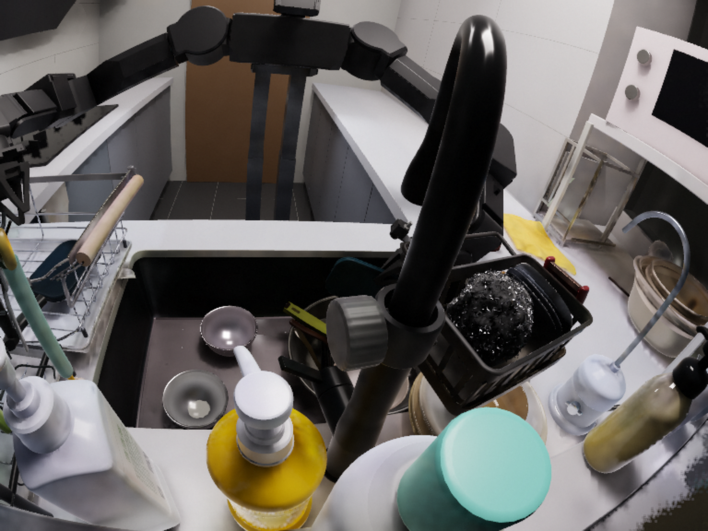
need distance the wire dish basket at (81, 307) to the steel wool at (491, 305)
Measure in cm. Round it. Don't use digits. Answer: Fifty-seven centimetres
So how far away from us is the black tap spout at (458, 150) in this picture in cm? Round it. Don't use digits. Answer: Fifteen centimetres
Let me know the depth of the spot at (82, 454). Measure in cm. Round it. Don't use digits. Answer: Fifteen centimetres
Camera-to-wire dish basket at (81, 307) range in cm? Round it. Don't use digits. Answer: Forty-four centimetres
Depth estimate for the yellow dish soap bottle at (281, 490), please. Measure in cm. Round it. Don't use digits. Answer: Nineteen centimetres
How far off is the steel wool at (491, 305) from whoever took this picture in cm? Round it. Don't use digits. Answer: Twenty-four centimetres
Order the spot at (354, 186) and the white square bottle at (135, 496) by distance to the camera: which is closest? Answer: The white square bottle at (135, 496)
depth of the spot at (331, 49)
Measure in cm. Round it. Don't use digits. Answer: Sixty-eight centimetres
